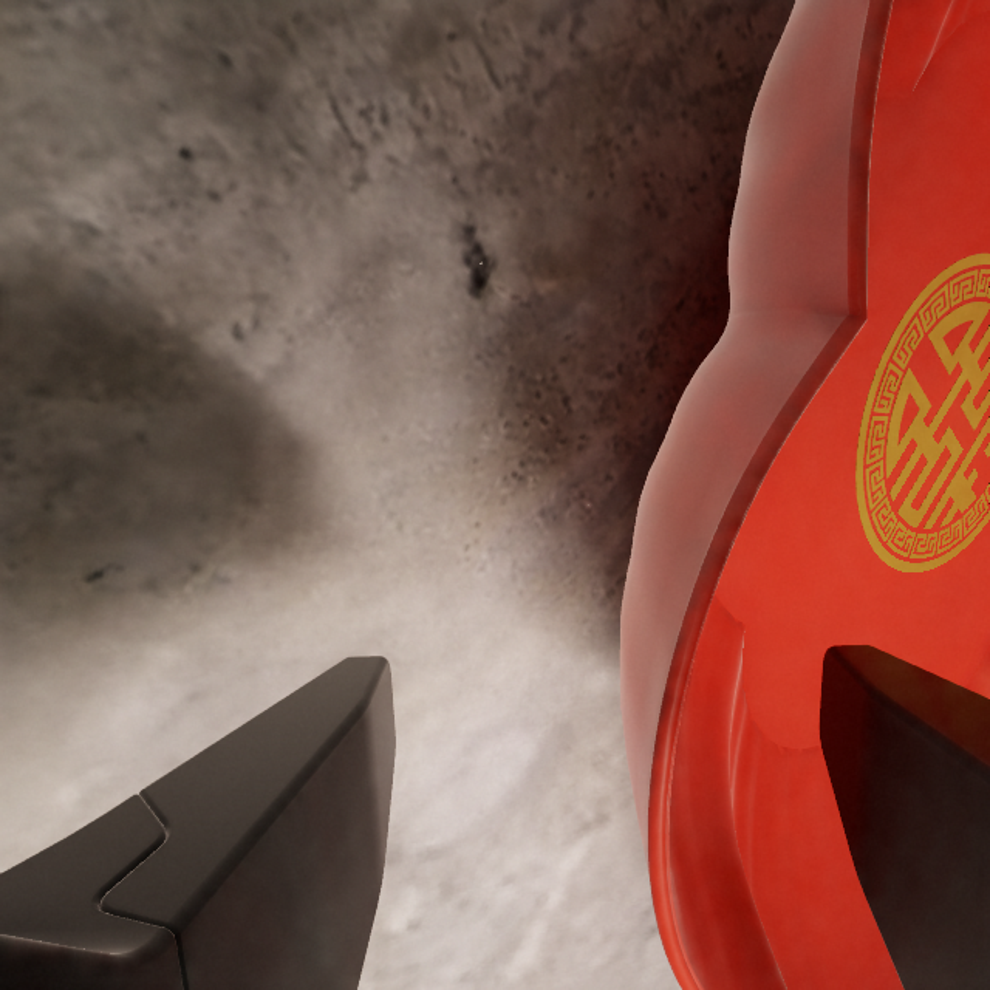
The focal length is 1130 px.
Prompt: how far sideways is the point at (x=486, y=525) from the tool tip
Reply in plain English.
Response: The side offset from the fingertips to the point at (x=486, y=525) works out to 13 millimeters to the left.

Prompt: Advance the TCP 90 millimeters along its approach direction: would it remain short of the point at (x=486, y=525)? Return a boolean.
Response: false

Prompt: How far is it, along the gripper's heading, from the fingertips to the point at (x=376, y=503)? Reply in plain English.
Response: The fingertips would draw level with the point at (x=376, y=503) after a forward move of 31 millimeters.

Prompt: how to center the jaws on the point at (x=720, y=20)? left or right, up or down, how much
Reply in plain English.
Response: Pointing the fingers straight at the point at (x=720, y=20) calls for a shift of 18 millimeters to the right and 66 millimeters up.

Prompt: I need to center on the point at (x=376, y=503). Shift left or right? Reply in plain English.
Response: Aligning the TCP with the point at (x=376, y=503) requires a shift to the left.

